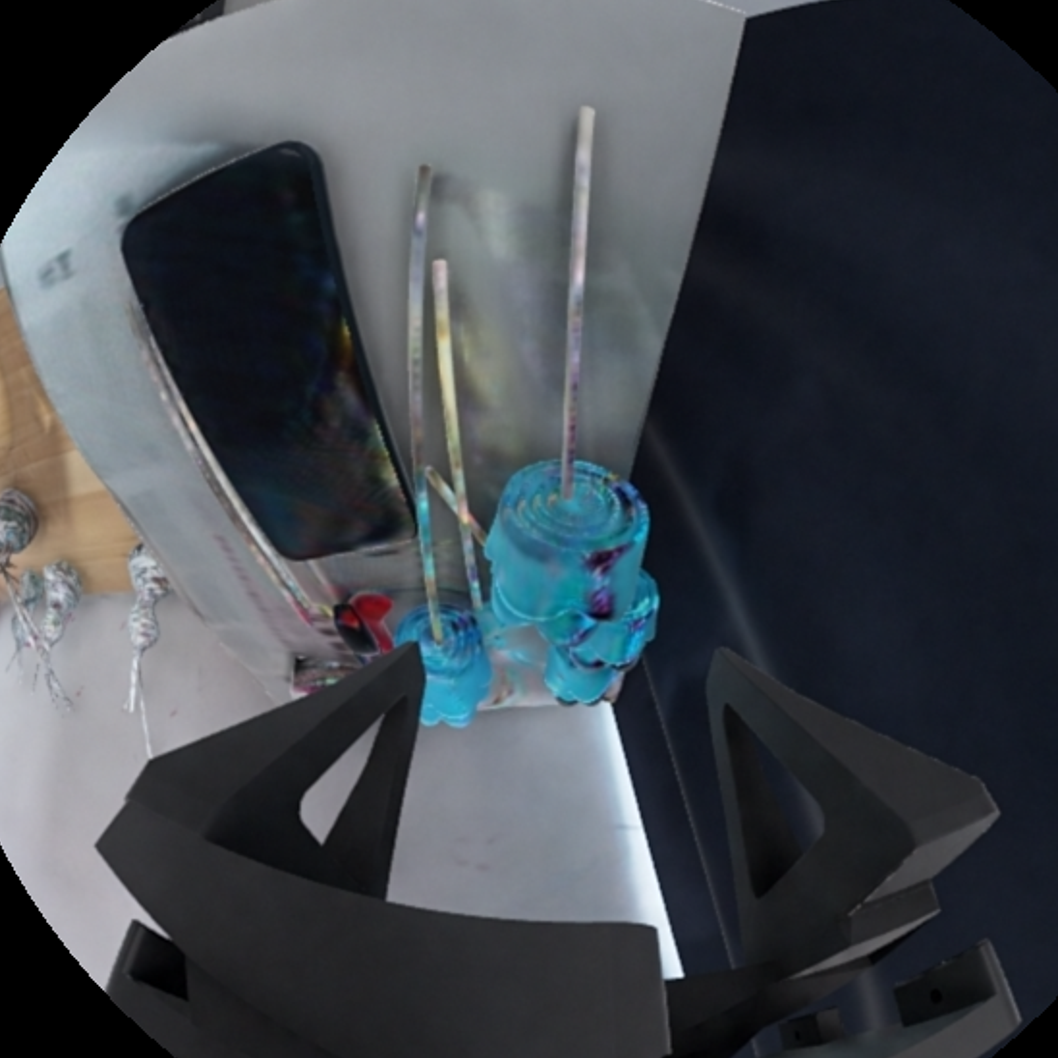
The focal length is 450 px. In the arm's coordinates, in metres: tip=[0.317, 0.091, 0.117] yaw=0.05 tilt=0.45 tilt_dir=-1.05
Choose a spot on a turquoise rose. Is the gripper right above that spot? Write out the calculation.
Turquoise rose: at (572, 516)
Going straight down, the gripper lands at: (541, 547)
Error right in the image ≈ 0.012 m
Error up in the image ≈ -0.002 m
Image right, in the arm's axes = (cos(yaw), sin(yaw)) = (cos(0.05), sin(0.05)) = (0.999, 0.050)
Image up, in the arm's axes = (-sin(yaw), cos(yaw)) = (-0.050, 0.999)
Move = error right * image right + error up * image up = 0.012 * (0.999, 0.050) + (-0.002) * (-0.050, 0.999) = (0.012, -0.001) m
Target = tip + move = (0.317, 0.091) + (0.012, -0.001) = (0.329, 0.090) m
Distance to move = sqrt(0.012^2 + (-0.001)^2) = 0.012 m
Lined up (within 0.02 m)? 0.012 < 0.02, so yes
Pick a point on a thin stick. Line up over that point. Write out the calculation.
Thin stick: at (136, 331)
Going straight down, the gripper lands at: (541, 547)
Error right in the image ≈ -0.132 m
Error up in the image ≈ 0.082 m
Image right, in the arm's axes = (cos(yaw), sin(yaw)) = (cos(0.05), sin(0.05)) = (0.999, 0.050)
Image up, in the arm's axes = (-sin(yaw), cos(yaw)) = (-0.050, 0.999)
Move = error right * image right + error up * image up = -0.132 * (0.999, 0.050) + 0.082 * (-0.050, 0.999) = (-0.136, 0.075) m
Target = tip + move = (0.317, 0.091) + (-0.136, 0.075) = (0.181, 0.166) m
Distance to move = sqrt((-0.136)^2 + 0.075^2) = 0.155 m
Lined up before moving (within 0.02 m)? 0.155 >= 0.02, so no
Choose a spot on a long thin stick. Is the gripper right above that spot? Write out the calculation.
Long thin stick: at (448, 402)
Going straight down, the gripper lands at: (541, 547)
Error right in the image ≈ -0.025 m
Error up in the image ≈ 0.026 m
Image right, in the arm's axes = (cos(yaw), sin(yaw)) = (cos(0.05), sin(0.05)) = (0.999, 0.050)
Image up, in the arm's axes = (-sin(yaw), cos(yaw)) = (-0.050, 0.999)
Move = error right * image right + error up * image up = -0.025 * (0.999, 0.050) + 0.026 * (-0.050, 0.999) = (-0.026, 0.025) m
Target = tip + move = (0.317, 0.091) + (-0.026, 0.025) = (0.291, 0.116) m
Distance to move = sqrt((-0.026)^2 + 0.025^2) = 0.036 m
Lined up (within 0.02 m)? 0.036 >= 0.02, so no
